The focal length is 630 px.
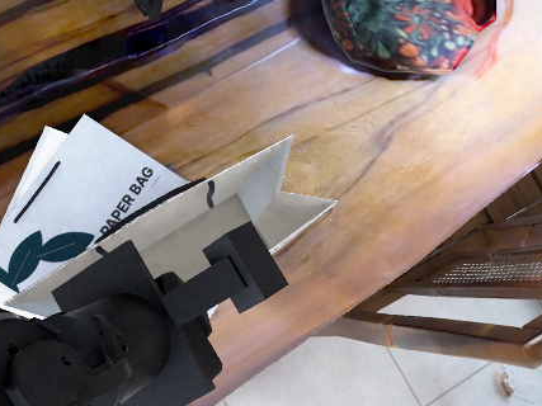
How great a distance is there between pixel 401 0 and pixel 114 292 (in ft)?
2.245

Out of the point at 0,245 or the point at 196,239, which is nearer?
the point at 196,239

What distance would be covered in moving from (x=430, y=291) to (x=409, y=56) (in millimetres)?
397

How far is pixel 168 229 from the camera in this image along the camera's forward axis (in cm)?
68.2

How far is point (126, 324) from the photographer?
1.113ft

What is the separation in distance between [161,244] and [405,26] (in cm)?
45.8

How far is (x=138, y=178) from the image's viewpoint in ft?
2.760

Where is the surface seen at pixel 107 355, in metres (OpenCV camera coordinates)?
(-0.079, 0.074, 0.301)

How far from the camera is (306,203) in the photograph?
50.5cm

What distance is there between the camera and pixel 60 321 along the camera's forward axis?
31.7 cm

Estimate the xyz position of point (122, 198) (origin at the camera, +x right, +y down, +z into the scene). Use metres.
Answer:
(-0.197, -0.006, 0.833)

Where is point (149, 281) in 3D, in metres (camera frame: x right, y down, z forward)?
(-0.073, 0.046, 0.374)

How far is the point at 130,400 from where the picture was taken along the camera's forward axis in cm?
38.4

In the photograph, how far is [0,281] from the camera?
788mm

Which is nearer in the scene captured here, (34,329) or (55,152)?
(34,329)

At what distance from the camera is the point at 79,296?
38.9cm

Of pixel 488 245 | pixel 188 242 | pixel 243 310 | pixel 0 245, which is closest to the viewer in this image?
pixel 243 310

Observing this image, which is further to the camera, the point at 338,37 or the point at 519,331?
the point at 338,37

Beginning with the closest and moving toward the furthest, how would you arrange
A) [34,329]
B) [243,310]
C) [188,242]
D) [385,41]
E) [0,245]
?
[34,329]
[243,310]
[188,242]
[0,245]
[385,41]

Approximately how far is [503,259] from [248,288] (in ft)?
2.683

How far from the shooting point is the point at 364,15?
0.875m

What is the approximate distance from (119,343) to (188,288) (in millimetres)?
53

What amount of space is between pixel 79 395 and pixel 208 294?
9.7cm
